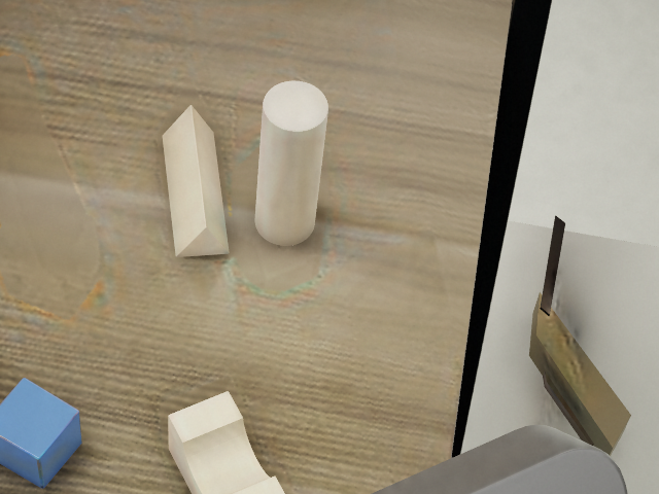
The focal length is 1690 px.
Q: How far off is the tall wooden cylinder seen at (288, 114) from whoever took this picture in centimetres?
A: 74.6
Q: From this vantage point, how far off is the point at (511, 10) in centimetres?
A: 93.2
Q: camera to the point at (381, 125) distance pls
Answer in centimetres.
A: 86.3
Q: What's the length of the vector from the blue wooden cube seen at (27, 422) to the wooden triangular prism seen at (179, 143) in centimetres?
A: 17.6
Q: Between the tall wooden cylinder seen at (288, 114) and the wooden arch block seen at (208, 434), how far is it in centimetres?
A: 14.5
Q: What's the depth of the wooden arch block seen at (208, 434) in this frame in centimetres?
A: 72.3
